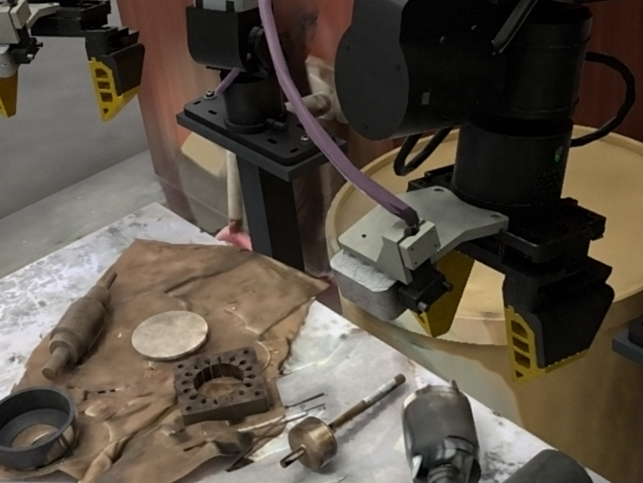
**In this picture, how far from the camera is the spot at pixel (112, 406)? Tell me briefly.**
I'd estimate 95 centimeters.

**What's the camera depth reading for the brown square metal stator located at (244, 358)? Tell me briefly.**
Approximately 96 centimeters.

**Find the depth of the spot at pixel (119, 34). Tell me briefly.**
Estimated at 101 centimeters.

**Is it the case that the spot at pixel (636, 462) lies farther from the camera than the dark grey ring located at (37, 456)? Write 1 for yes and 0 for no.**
1

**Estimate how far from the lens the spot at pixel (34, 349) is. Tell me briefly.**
I'd estimate 103 centimeters.

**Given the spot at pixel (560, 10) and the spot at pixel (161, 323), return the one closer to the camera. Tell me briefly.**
The closer one is the spot at pixel (560, 10).

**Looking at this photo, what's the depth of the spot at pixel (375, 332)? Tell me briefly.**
It's about 110 centimeters away.

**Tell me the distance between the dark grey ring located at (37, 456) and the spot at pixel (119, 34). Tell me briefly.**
It comes to 36 centimeters.

